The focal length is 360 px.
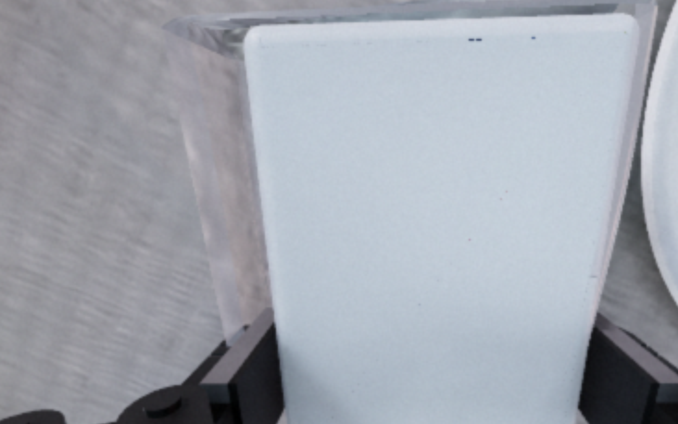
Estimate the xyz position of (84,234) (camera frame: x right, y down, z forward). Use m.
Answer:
(-0.075, 0.010, 0.126)

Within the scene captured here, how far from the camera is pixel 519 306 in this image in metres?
0.070

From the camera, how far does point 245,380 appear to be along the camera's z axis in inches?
2.63

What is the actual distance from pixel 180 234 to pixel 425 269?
0.081 meters

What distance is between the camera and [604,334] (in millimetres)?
67

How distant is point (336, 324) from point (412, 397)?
2.6 cm

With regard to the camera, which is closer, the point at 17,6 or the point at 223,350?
the point at 223,350

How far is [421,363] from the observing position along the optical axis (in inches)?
3.00

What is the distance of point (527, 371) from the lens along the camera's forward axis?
0.235ft

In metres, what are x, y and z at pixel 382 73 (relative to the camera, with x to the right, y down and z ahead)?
(0.010, -0.024, 0.069)

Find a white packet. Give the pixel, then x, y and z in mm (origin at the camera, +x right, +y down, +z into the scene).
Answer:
(423,208), at (18, 0, 71)

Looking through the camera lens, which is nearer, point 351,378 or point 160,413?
point 160,413

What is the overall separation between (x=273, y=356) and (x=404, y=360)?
0.099 feet

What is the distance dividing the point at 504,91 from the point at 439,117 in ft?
0.041

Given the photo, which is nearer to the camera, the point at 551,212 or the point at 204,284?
the point at 551,212

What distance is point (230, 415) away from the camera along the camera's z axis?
0.064m

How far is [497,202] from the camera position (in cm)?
6.8

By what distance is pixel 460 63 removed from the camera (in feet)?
0.215
